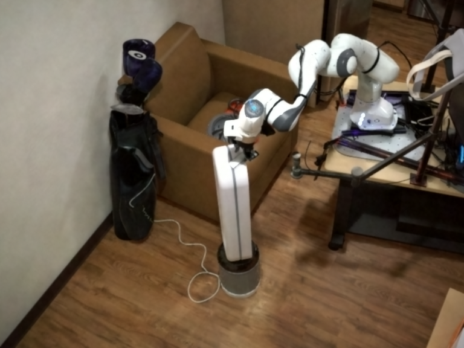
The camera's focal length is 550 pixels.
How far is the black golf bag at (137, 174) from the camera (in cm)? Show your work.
Physical span ≈ 30.4 cm
Edges: (109, 175), (166, 174)
Span in the image = √((166 − 109)² + (175 − 174)²) = 57 px
Depth = focal length × physical span / span in the image = 550 × 30.4 / 57 = 293.3 cm
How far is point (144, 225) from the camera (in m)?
3.096
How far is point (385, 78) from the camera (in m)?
2.320
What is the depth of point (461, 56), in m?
1.849
